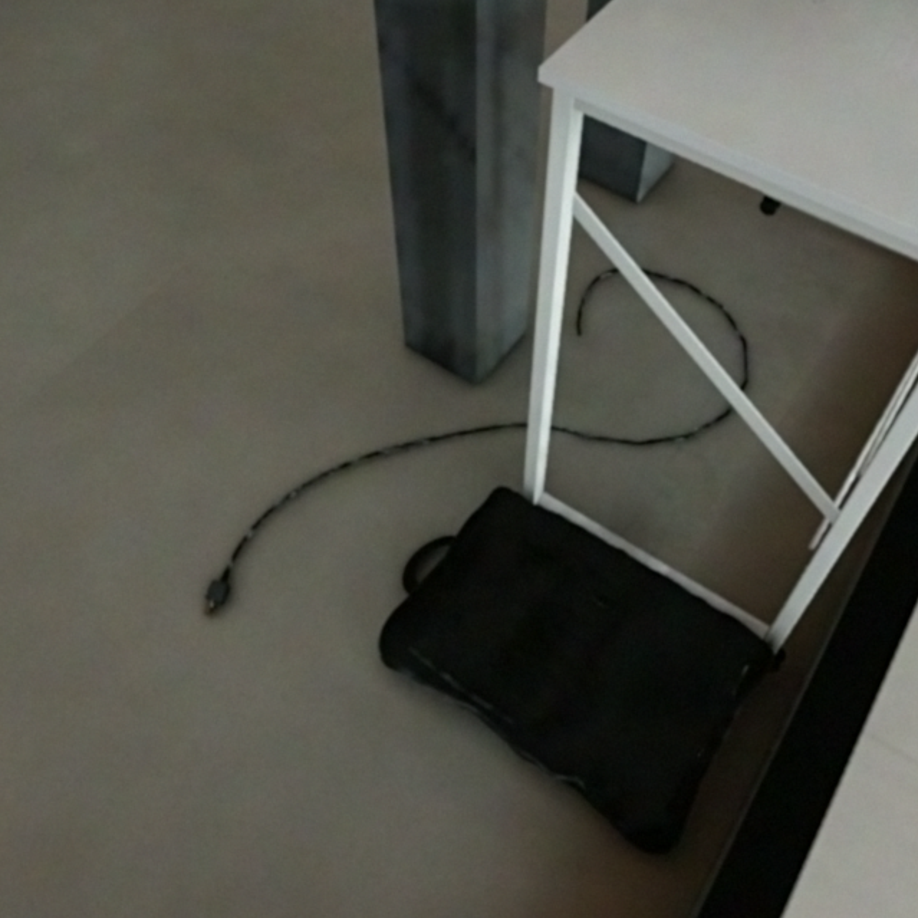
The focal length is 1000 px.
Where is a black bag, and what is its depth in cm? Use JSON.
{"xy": [522, 627], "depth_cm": 121.7}
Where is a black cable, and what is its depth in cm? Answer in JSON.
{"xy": [220, 594], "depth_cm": 131.8}
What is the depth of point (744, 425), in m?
1.51
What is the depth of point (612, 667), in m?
1.20
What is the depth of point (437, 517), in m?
1.41
